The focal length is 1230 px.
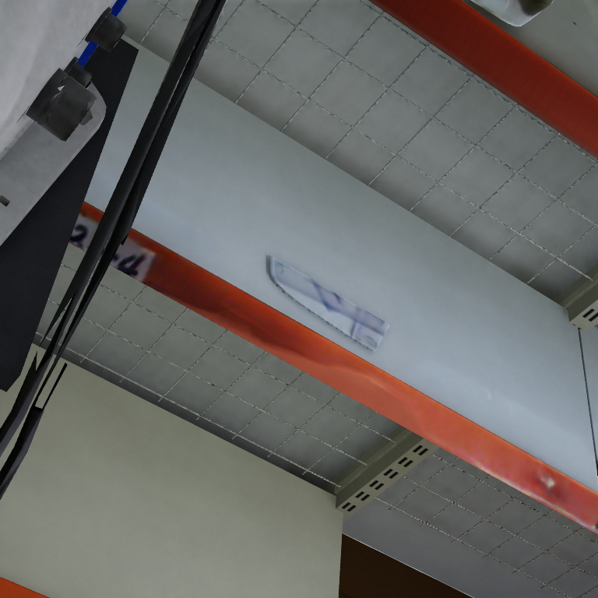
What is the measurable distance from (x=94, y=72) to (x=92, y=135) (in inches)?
1.94

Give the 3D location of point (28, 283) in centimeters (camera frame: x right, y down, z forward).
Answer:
(-10.8, -0.6, 48.8)

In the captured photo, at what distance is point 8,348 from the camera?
0.462 meters

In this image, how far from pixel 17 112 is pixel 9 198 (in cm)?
5.7

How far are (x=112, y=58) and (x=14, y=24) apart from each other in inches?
6.88

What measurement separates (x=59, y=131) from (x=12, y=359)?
92 millimetres

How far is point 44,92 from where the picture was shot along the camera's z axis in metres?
0.475

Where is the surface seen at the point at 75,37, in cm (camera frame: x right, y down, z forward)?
(-8.6, -10.1, 47.3)

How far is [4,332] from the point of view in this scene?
0.465 m

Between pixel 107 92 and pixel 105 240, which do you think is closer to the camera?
pixel 105 240

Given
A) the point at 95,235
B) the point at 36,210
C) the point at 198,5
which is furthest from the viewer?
the point at 36,210

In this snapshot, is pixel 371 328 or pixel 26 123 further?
pixel 371 328

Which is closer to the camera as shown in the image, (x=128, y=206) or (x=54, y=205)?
(x=128, y=206)

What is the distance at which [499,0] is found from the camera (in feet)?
3.044

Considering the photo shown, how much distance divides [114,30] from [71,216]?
8.1cm

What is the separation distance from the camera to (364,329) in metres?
1.247

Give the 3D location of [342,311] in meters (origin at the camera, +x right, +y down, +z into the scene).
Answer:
(0.045, 0.013, 1.243)

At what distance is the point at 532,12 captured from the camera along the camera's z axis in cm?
93.7

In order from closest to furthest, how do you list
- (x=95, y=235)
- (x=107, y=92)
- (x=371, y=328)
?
(x=95, y=235), (x=107, y=92), (x=371, y=328)

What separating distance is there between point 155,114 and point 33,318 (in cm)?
10.9

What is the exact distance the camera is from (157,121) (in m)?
0.417

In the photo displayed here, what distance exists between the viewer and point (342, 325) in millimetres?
1229

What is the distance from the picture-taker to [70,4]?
461mm
